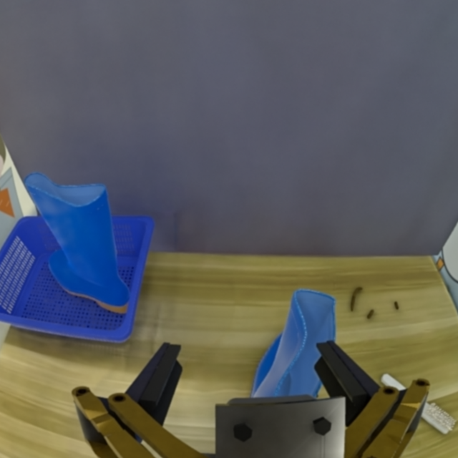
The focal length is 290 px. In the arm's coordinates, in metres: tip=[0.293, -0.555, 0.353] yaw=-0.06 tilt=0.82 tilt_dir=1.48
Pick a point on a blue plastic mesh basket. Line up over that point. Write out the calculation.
Blue plastic mesh basket: pixel (142, 234)
Going straight down, the gripper lands at: (234, 411)
Gap right in the picture ≈ -0.191 m
Gap up in the picture ≈ 0.318 m
Picture right, in the arm's axes = (cos(yaw), sin(yaw)) = (cos(-0.06), sin(-0.06)) = (0.998, -0.060)
Picture up, in the arm's axes = (-sin(yaw), cos(yaw)) = (0.060, 0.998)
Move = gap right × picture right + gap up × picture up = -0.191 × (0.998, -0.060) + 0.318 × (0.060, 0.998) = (-0.172, 0.329) m
New position = tip + move = (0.293, -0.555) + (-0.172, 0.329) = (0.121, -0.226) m
Distance to move = √((-0.172)² + 0.329²) = 0.371 m
Lined up before the move (within 0.02 m)? 0.371 ≥ 0.02, so no
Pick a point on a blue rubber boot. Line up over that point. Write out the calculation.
Blue rubber boot: pixel (76, 207)
Going straight down, the gripper lands at: (234, 411)
Gap right in the picture ≈ -0.203 m
Gap up in the picture ≈ 0.164 m
Picture right, in the arm's axes = (cos(yaw), sin(yaw)) = (cos(-0.06), sin(-0.06)) = (0.998, -0.060)
Picture up, in the arm's axes = (-sin(yaw), cos(yaw)) = (0.060, 0.998)
Move = gap right × picture right + gap up × picture up = -0.203 × (0.998, -0.060) + 0.164 × (0.060, 0.998) = (-0.193, 0.176) m
New position = tip + move = (0.293, -0.555) + (-0.193, 0.176) = (0.100, -0.379) m
Distance to move = √((-0.193)² + 0.176²) = 0.261 m
Lined up before the move (within 0.02 m)? 0.261 ≥ 0.02, so no
